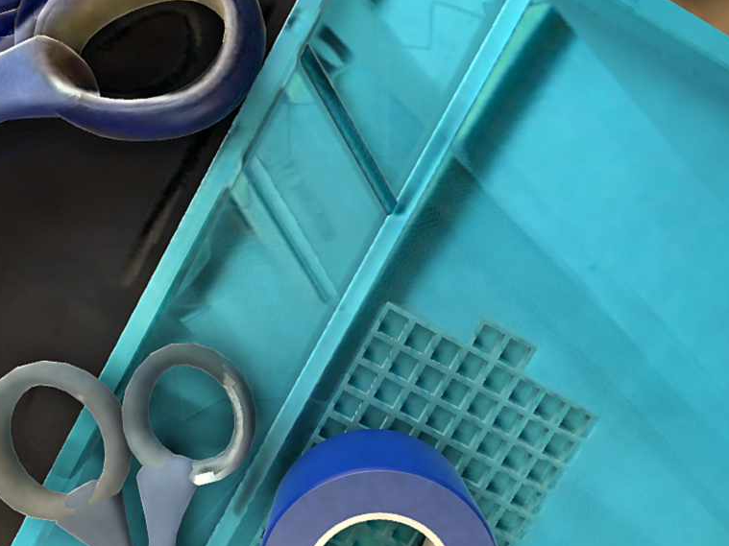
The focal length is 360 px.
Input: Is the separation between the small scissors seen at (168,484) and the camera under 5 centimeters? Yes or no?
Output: No.
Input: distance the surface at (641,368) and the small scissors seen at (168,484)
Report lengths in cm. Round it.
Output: 12 centimeters.
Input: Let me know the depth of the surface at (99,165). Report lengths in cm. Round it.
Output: 9 centimeters.
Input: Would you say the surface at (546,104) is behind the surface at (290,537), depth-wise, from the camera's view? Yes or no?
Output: Yes.
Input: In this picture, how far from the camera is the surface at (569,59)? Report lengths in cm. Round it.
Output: 10 centimeters.
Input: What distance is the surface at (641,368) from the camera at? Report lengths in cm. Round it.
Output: 10 centimeters.
